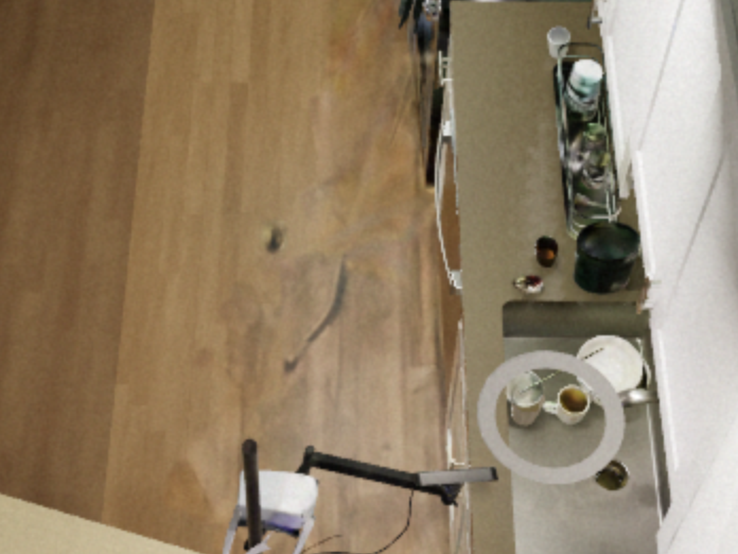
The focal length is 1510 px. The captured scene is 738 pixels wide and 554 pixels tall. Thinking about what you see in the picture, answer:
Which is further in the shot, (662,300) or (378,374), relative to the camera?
(378,374)

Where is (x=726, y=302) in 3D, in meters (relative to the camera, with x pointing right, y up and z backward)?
(0.585, -0.041, -2.512)

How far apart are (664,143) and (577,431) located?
3.444 feet

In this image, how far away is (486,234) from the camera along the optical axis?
389.9 centimetres

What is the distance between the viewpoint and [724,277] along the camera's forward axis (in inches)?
99.44

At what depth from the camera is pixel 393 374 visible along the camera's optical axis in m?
4.74

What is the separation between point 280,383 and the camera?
185.49 inches

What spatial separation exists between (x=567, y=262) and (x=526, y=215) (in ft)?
0.55

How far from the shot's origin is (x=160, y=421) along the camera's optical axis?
15.203 ft

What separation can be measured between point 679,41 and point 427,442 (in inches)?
80.01

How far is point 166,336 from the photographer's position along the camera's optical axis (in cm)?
478.8

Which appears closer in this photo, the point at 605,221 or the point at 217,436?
the point at 605,221

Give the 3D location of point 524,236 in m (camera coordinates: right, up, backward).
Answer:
(0.399, 0.104, -3.898)

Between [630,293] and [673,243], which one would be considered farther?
[630,293]

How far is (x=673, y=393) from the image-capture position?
114.39 inches

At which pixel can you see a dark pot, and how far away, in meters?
(613, 255), 3.840 meters

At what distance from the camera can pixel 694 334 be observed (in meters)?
2.73

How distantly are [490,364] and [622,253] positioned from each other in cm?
44.7
